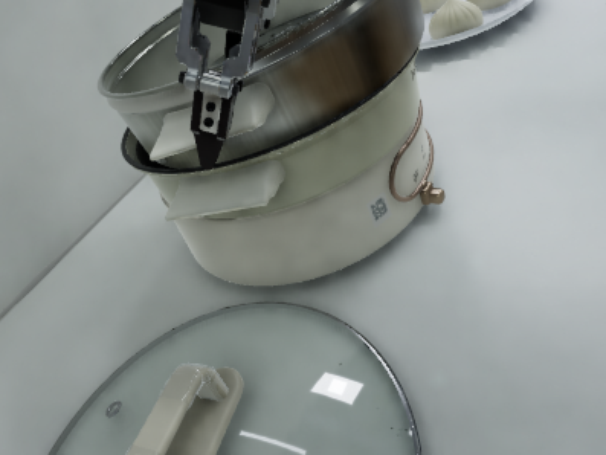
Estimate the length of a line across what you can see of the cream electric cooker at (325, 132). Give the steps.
Physical size: about 23.3 cm
Edges: (153, 183), (419, 105)
Size in pixels = sqrt((419 - 153)^2 + (183 - 105)^2) = 277 px
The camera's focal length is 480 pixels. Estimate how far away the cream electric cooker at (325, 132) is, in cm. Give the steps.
Depth = focal length * physical size / size in pixels = 480 * 23.3 / 277 = 40.4 cm
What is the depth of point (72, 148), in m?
0.64
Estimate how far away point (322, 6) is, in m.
0.56
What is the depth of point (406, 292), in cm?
38.3
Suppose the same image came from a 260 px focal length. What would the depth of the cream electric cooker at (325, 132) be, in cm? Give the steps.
Depth = focal length * physical size / size in pixels = 260 * 23.3 / 277 = 21.9 cm
